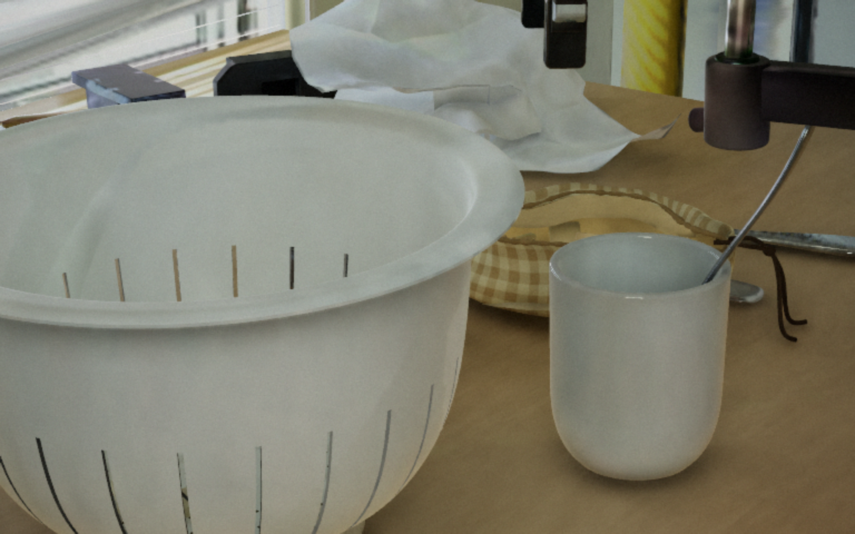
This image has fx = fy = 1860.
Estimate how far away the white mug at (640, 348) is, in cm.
89.2
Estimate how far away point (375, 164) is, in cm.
86.4
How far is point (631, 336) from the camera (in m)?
0.82
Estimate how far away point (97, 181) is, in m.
0.87
